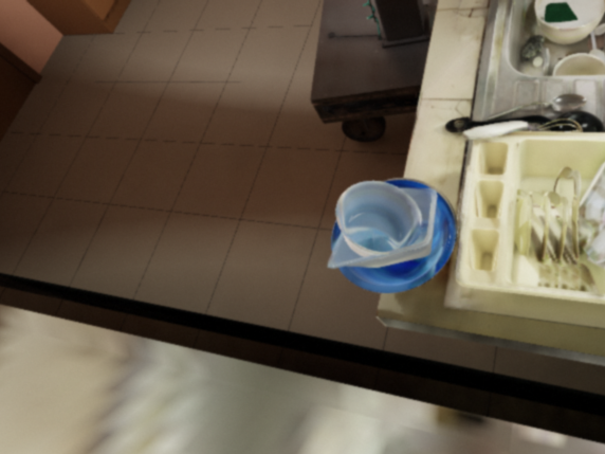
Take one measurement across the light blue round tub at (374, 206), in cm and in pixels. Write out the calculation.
Actual size ≈ 13.2 cm
Opposite edges: (341, 230), (415, 202)
Size in pixels = √((415 − 341)² + (230 − 202)²) = 79 px
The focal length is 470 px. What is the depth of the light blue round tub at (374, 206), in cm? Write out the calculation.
Distance from the camera = focal length × actual size / size in pixels = 470 × 13.2 / 79 = 78.5 cm
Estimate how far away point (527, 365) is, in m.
1.547
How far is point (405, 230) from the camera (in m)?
0.798
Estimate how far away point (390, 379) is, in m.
1.642
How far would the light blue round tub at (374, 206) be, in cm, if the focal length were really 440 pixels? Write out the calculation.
Distance from the camera = focal length × actual size / size in pixels = 440 × 13.2 / 79 = 73.5 cm
